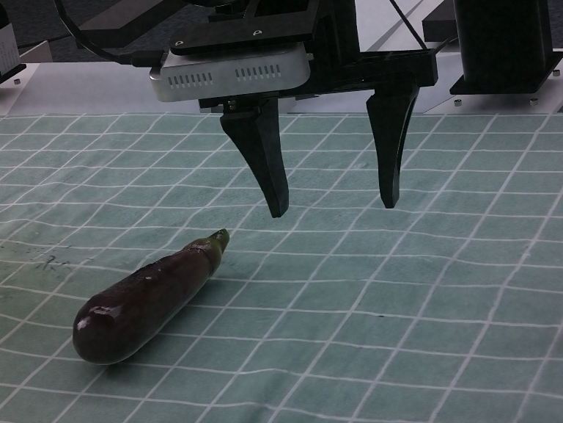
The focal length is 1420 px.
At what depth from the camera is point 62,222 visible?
1174 mm

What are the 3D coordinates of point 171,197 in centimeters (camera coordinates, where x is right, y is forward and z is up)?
(-9.2, 118.2, 1.1)

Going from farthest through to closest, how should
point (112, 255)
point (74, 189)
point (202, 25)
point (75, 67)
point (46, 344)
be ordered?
point (75, 67) > point (74, 189) > point (112, 255) > point (46, 344) > point (202, 25)

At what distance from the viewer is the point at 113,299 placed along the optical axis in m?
0.925

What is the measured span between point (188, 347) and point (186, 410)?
0.080 meters

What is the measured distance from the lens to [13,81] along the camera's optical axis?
1.590 metres

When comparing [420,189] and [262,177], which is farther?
[420,189]

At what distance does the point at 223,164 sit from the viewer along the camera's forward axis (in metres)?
1.233

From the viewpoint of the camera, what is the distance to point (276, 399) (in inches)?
33.74

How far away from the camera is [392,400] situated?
0.837 meters

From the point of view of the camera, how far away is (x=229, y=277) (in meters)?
1.026

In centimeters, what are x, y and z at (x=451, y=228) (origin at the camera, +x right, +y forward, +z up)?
(12.4, 103.7, -1.3)

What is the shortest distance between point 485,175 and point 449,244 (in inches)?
4.87

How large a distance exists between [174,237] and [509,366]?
34.5 centimetres

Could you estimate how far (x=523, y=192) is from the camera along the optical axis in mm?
1075

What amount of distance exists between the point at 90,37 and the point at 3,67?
0.273 m

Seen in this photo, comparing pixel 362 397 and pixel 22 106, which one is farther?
pixel 22 106

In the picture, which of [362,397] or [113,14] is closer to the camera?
[362,397]

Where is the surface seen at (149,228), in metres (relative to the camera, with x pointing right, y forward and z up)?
(-0.104, 1.128, -0.014)

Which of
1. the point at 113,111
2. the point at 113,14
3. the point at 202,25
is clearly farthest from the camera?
the point at 113,14

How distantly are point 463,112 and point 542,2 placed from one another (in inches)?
4.77

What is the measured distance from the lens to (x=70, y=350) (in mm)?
965

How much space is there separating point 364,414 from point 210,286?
223 millimetres
